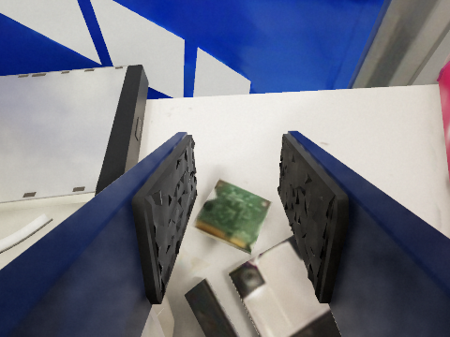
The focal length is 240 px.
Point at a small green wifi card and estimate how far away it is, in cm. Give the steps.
Pixel: (225, 202)
Opposite edges: (204, 202), (261, 229)
Span in pixels = √((261 − 204)² + (229 − 202)²) = 63 px
Real span ≈ 2.8 cm
Distance = focal length × real span / span in pixels = 240 × 2.8 / 63 = 10.7 cm
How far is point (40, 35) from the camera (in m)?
0.16
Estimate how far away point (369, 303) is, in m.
0.03
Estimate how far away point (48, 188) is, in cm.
10.4
